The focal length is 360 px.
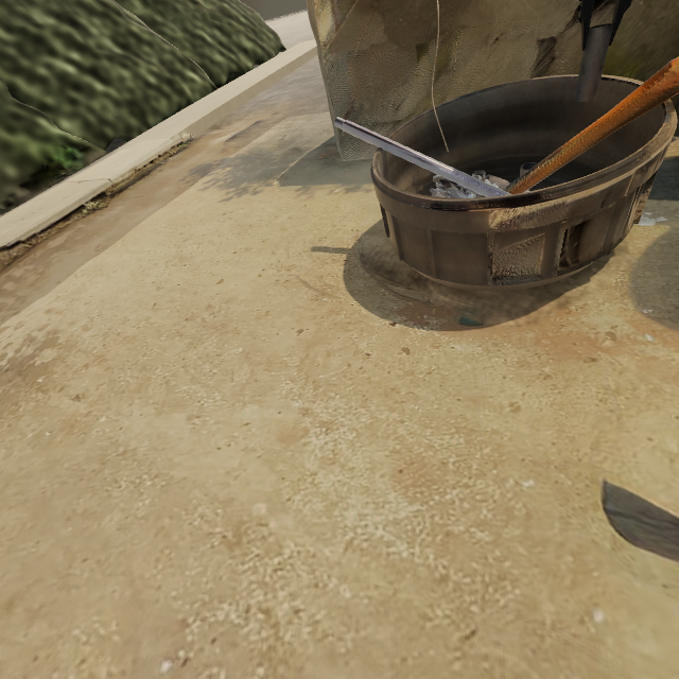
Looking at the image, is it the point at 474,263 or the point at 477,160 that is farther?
the point at 477,160

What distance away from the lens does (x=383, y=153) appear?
22.30 inches

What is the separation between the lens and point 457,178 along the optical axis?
0.527 meters

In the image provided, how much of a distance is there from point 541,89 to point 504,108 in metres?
0.057

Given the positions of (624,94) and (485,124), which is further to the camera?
(485,124)

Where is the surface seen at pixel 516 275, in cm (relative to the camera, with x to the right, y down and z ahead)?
(22.5, -8.2, 45.6)

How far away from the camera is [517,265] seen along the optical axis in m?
0.445

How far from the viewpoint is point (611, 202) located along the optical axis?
1.259 ft

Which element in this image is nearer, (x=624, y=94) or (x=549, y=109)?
(x=624, y=94)

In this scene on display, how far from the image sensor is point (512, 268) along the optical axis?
1.474ft

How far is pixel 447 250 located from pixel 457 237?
0.028m

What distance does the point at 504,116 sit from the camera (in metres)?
0.617

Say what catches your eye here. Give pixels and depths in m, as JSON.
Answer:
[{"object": "long orange rod", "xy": [660, 88], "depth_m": 0.395}, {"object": "long silver bar", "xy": [445, 171], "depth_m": 0.530}]

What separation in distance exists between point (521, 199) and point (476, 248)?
0.253 feet

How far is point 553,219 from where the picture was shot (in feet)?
1.266

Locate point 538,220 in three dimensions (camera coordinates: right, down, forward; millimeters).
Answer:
(215, -129, 387)

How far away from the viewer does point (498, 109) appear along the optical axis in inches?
24.12

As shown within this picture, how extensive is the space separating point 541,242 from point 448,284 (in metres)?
0.136
